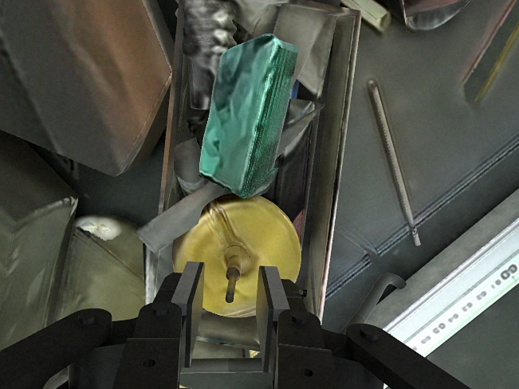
To land the fingertips on the thin straight stick near (410, 220), translate the gripper 10.5 cm right, 0.6 cm up and 8.3 cm forward.
The forward distance from the fingertips along the gripper's pointing direction to the teal block near (241, 68) is 1.5 cm.
The lateral offset of the teal block near (241, 68) from the gripper fingertips is 0.5 cm right.
